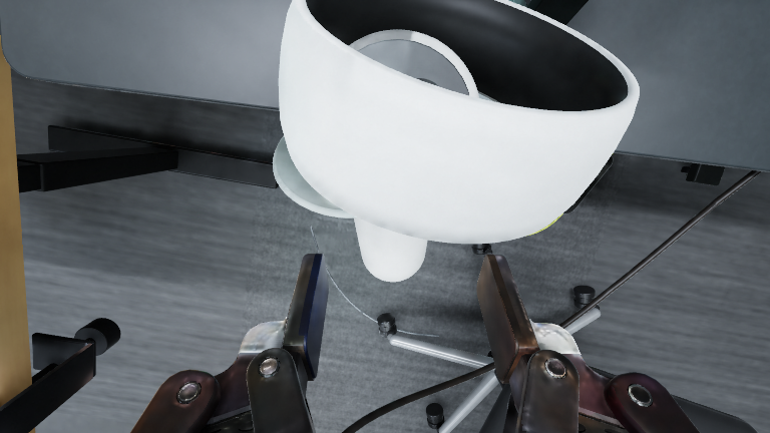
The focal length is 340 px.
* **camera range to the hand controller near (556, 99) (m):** 0.109
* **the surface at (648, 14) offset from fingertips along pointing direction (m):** 0.116
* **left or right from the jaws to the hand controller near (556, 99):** right
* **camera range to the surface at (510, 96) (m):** 0.124
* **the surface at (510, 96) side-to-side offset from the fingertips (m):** right by 0.038
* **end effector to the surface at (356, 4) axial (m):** 0.027
